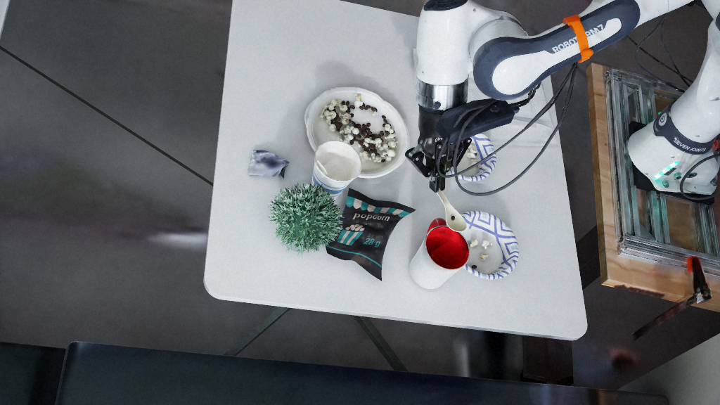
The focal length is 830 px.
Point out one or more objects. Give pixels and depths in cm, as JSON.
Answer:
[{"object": "white plate", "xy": [370, 168], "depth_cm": 168.8}, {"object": "cream spoon", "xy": [455, 223], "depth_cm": 149.3}, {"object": "green potted plant", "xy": [298, 223], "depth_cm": 146.3}]

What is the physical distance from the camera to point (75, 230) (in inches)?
87.66

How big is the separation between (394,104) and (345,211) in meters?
0.32

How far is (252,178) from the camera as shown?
1.60m

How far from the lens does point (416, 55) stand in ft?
6.15

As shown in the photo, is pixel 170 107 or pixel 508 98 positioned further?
pixel 170 107

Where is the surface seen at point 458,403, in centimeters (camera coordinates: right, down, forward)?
(20.9, 42.5, 175.5)

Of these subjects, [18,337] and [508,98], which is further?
[18,337]

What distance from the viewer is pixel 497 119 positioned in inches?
53.47

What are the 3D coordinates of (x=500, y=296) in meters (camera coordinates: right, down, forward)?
(0.277, 0.184, 1.631)

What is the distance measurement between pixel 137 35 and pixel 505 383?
5.183ft

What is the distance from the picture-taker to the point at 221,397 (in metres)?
1.61

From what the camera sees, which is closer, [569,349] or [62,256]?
[62,256]

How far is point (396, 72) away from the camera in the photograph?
1.84 metres

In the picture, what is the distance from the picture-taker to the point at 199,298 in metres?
2.23

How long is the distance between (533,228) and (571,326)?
221 mm

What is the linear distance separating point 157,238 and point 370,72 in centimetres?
83.7

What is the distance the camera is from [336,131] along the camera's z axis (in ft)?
5.61
